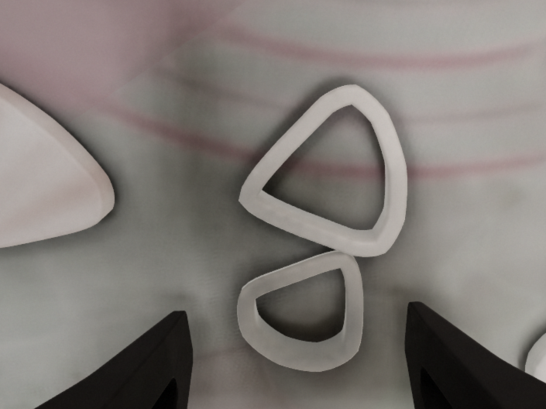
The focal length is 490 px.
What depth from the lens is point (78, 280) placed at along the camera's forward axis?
128mm

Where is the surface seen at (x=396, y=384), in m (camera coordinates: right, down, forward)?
(0.034, 0.050, 0.134)

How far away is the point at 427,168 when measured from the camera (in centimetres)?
11.3

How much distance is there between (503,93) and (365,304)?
61mm

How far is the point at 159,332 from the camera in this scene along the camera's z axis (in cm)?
9.8

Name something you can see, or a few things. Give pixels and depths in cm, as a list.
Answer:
- white rounded triangular cutter [286,146]: 10.5 cm

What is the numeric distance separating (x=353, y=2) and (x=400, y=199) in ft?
0.14

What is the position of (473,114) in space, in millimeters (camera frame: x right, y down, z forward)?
(46, -20, 109)

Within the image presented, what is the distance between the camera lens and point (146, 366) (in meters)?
0.09

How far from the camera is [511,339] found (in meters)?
0.13

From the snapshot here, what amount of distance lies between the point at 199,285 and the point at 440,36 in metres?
0.08

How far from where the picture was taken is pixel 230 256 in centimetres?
12.4

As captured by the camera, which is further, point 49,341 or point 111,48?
point 49,341

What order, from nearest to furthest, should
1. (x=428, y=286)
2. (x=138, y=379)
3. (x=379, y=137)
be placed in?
(x=138, y=379) < (x=379, y=137) < (x=428, y=286)

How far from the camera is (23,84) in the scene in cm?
11.2

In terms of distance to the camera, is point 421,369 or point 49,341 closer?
point 421,369

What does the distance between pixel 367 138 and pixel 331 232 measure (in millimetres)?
23

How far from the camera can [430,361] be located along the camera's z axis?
0.300 feet
